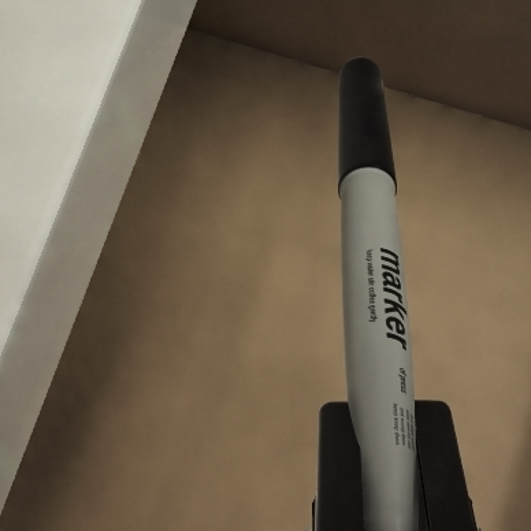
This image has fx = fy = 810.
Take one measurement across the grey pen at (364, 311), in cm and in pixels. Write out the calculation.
Real span ≈ 1.2 cm
Edge pixels: (342, 313), (407, 308)
Span in the image = √((407 - 342)² + (313 - 308)²) = 65 px
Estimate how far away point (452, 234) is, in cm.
36.9
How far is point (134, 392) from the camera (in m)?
0.355
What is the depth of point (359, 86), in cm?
19.3
